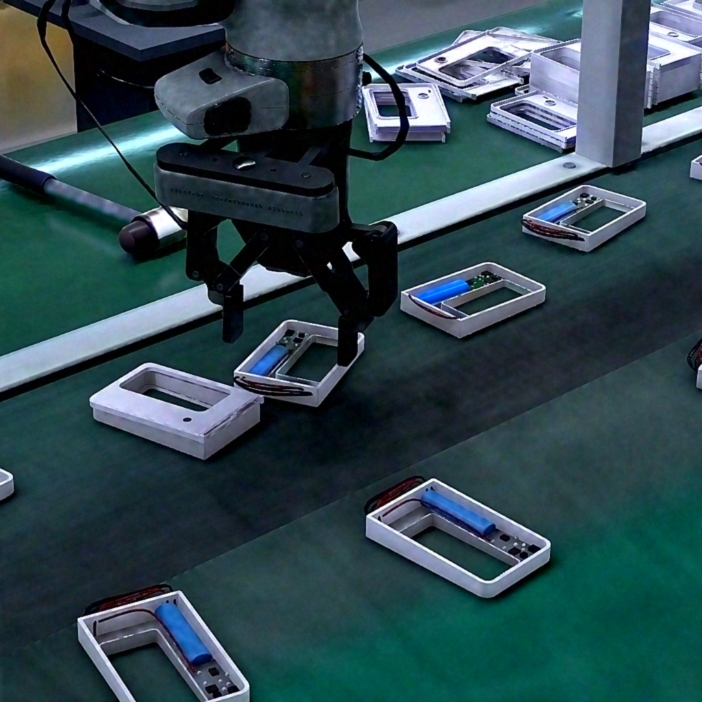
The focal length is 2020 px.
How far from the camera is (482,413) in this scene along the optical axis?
1372mm

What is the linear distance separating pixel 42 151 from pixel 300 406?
490 mm

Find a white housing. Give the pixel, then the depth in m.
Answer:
(120, 622), 1.131 m

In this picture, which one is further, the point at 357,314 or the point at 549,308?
the point at 549,308

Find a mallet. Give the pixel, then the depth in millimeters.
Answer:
(159, 232), 1558 millimeters

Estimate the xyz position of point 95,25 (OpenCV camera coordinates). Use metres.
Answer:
(-0.254, -0.324, 2.006)

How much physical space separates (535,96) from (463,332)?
45.8 centimetres

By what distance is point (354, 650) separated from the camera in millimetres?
1122

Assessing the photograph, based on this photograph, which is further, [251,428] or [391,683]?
[251,428]

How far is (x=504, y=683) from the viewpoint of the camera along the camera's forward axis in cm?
109.8

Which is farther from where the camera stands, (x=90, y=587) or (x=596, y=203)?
(x=596, y=203)

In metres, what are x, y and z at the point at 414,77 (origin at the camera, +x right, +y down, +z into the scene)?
(0.060, -0.260, 1.918)

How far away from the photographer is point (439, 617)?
3.780 feet

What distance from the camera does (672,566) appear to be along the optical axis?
120.3cm

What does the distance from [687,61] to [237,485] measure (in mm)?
793

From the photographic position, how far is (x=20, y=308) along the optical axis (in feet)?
4.873

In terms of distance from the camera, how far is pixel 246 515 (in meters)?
1.252

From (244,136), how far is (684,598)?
406mm

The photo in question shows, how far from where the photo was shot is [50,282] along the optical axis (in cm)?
152.5
